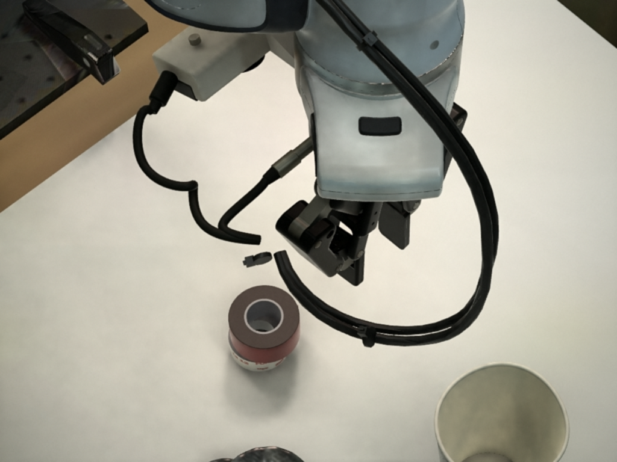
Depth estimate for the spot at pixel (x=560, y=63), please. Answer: approximately 1.4 m
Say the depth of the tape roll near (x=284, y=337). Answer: approximately 1.2 m
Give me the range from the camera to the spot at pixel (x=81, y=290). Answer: approximately 1.3 m
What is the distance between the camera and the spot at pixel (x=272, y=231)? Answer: approximately 1.3 m
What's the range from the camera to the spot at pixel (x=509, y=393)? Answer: approximately 1.1 m
